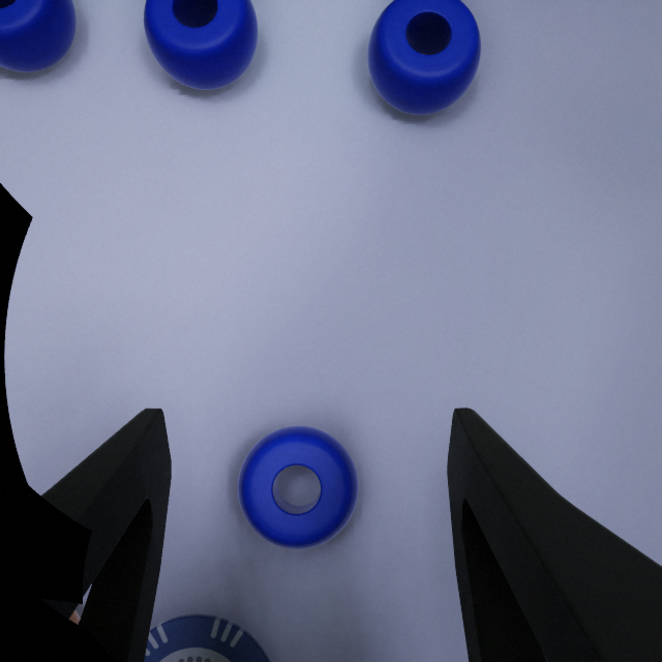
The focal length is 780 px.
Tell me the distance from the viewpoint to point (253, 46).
Around 19.9 centimetres.
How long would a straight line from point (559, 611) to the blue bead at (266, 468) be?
10.7 centimetres
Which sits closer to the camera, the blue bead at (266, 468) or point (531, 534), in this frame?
Point (531, 534) is closer to the camera.
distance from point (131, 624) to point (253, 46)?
14.4 centimetres or so.
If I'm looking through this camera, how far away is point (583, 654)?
About 6.8 centimetres from the camera.
